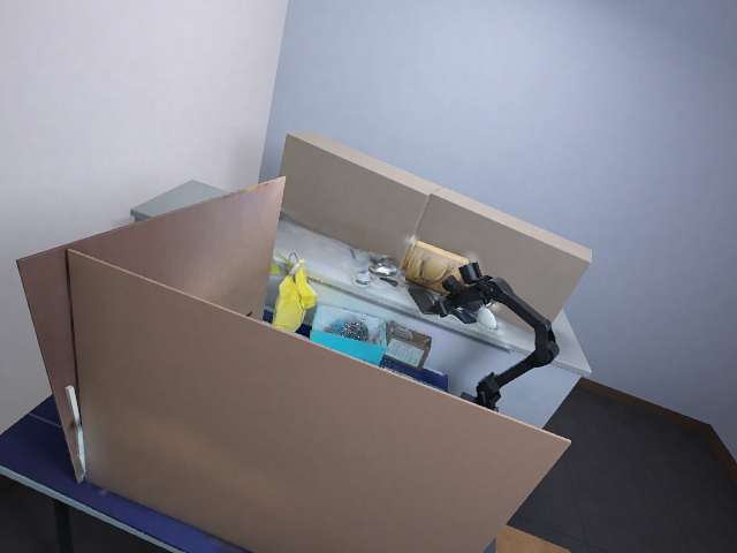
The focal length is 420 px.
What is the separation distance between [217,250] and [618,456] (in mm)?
2790

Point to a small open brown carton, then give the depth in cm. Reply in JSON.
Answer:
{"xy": [411, 356], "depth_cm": 161.1}

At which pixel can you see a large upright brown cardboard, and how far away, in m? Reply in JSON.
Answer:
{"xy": [168, 438], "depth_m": 0.808}

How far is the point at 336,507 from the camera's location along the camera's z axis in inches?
31.30

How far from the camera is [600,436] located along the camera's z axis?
2.793m

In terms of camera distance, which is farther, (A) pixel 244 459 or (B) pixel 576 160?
(B) pixel 576 160

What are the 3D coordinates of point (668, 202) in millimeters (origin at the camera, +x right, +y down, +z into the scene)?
(1751, -435, 2544)

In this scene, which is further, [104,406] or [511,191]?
[511,191]

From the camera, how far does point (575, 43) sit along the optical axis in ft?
7.506

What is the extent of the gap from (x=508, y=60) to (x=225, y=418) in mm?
2419

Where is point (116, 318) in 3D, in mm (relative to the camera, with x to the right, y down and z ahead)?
(-425, 71, 691)

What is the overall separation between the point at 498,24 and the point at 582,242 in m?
1.390

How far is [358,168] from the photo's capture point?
1752mm

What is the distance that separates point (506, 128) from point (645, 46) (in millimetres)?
748

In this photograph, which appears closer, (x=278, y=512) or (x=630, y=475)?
(x=278, y=512)

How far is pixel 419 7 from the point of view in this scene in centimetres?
234.5

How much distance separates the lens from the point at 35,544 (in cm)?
140.1

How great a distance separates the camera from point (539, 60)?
235.2 centimetres

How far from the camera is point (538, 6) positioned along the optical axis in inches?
88.45

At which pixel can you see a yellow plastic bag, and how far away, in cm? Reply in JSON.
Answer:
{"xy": [283, 315], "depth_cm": 153.0}
